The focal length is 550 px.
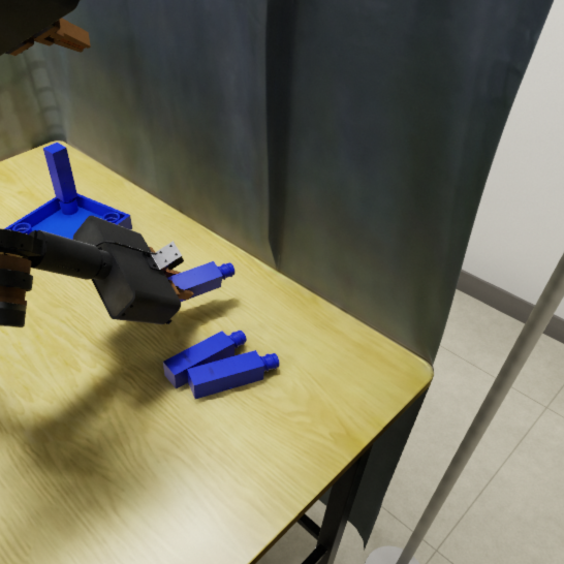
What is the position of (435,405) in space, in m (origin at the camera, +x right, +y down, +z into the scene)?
(0.439, 0.371, 1.654)

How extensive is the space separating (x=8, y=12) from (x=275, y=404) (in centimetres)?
51.5

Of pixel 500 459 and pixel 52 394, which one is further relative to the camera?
pixel 500 459

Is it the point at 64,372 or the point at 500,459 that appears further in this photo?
the point at 500,459

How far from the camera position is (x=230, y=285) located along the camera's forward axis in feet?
2.890

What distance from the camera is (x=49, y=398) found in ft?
2.246

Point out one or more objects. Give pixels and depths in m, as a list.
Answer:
- blue table leg [215,274]: 0.791 m

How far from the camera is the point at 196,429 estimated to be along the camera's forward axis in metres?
0.668

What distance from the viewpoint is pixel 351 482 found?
937 mm

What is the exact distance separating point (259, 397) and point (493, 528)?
3.183ft

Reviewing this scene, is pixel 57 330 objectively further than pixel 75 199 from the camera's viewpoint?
No

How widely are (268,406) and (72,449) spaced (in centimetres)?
25.2

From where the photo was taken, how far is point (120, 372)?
0.727 m

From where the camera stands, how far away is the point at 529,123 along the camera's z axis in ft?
5.448

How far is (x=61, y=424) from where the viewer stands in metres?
0.656

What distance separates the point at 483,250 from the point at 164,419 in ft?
4.987

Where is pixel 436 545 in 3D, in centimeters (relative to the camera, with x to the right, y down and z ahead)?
(36.4, 64.1, 132.9)

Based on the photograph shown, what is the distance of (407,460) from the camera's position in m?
1.503
